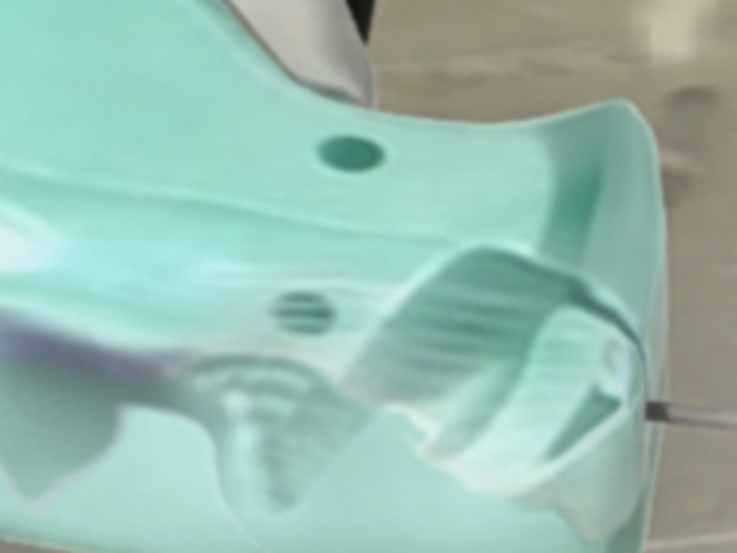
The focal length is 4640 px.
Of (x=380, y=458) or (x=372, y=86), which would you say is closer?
(x=380, y=458)

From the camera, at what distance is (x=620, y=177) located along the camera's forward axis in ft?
1.361

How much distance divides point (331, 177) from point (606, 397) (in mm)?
34

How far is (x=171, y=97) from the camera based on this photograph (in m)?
0.422

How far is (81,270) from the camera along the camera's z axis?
40.5cm

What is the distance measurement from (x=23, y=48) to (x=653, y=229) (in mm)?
61

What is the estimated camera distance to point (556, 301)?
40.5cm

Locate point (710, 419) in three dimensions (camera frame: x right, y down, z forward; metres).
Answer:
(0.030, 0.013, 0.408)

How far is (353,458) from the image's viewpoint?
1.302ft

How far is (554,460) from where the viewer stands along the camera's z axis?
398 millimetres

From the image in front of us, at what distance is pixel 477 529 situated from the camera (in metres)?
0.399

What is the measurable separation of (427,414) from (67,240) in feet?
0.118

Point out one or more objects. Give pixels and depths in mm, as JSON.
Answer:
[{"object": "mint green tagging gun", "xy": [177, 141], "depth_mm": 417}]

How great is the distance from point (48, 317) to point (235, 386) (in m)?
0.018

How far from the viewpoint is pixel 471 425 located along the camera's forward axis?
1.308ft

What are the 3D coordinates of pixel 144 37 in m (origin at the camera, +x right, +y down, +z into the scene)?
(-0.021, -0.022, 0.429)
